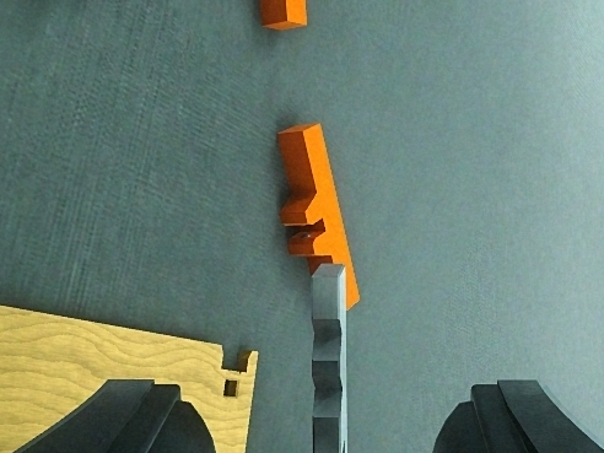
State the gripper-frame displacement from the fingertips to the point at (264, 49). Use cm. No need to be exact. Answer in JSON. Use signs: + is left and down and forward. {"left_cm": 5, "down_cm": -6, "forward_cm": 29}
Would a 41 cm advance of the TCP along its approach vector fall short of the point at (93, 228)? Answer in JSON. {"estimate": false}
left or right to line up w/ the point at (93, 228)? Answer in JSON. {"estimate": "left"}
